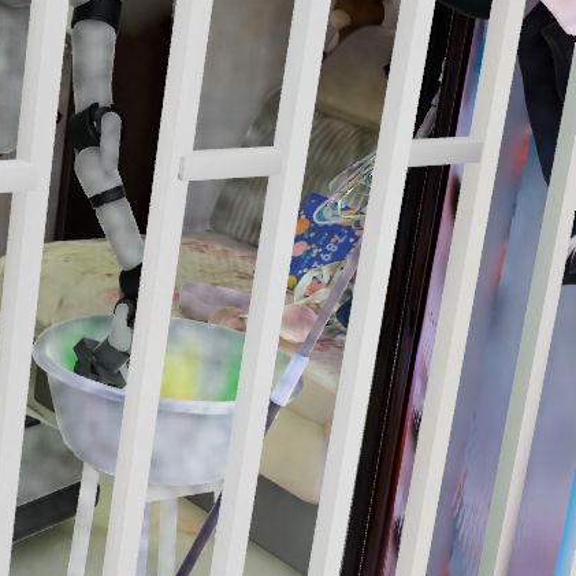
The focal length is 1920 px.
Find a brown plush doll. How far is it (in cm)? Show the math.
Position in the image: (367, 10)
Edges: (335, 2), (384, 7)
Apparent span = sqrt((384 - 335)^2 + (7 - 2)^2) = 49 px
True span ≈ 11.8 cm
Depth = focal length * true span / apparent span = 1920 * 11.8 / 49 = 462.4 cm
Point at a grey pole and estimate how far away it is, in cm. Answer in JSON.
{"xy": [352, 263], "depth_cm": 314.2}
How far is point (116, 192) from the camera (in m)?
3.39
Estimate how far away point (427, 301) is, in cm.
314.6
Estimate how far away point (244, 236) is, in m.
4.58
